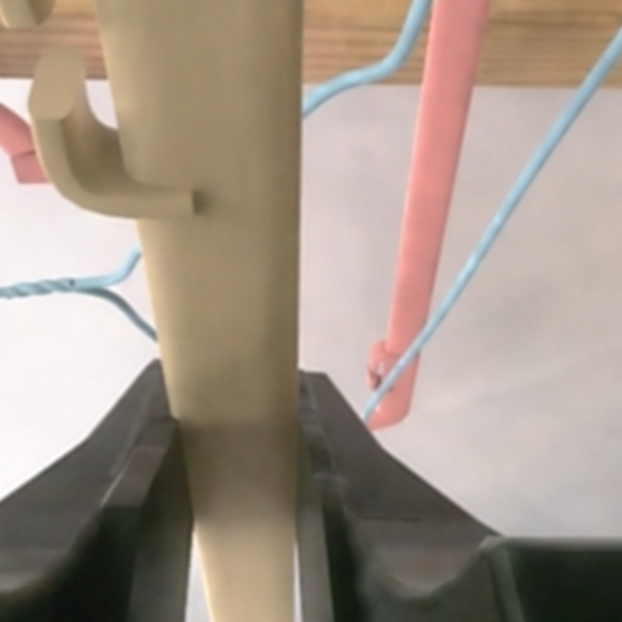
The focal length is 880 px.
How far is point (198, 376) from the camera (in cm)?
10.7
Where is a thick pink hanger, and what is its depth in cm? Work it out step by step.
Location: (449, 120)
Endpoints: (413, 152), (458, 161)
Span in pixels = sqrt((458 - 413)^2 + (161 - 152)^2) = 46 px
True span: about 1.7 cm
Depth = focal length * true span / span in pixels = 880 * 1.7 / 46 = 32.5 cm
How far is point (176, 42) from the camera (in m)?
0.071
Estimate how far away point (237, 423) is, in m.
0.115
